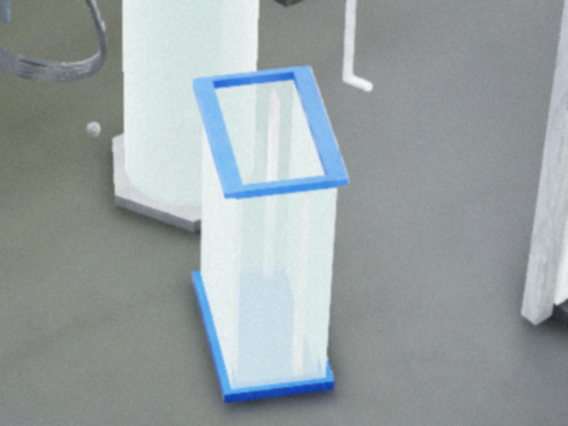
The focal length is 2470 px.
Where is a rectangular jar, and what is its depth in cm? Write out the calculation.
Pixel: (289, 237)
Edge pixels: (270, 69), (270, 397)
Apparent size = 397 - 69 = 328 px
True size ≈ 12.2 cm
Depth = focal length * true size / apparent size = 2470 * 12.2 / 328 = 91.9 cm
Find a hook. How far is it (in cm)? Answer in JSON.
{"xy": [348, 77], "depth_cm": 90.7}
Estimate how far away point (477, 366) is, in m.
0.934
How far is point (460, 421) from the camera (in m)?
0.914
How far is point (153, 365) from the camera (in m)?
0.940
